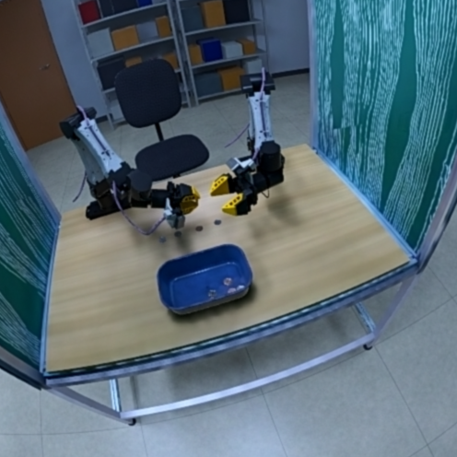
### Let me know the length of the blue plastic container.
The overall length of the blue plastic container works out to 0.246m.

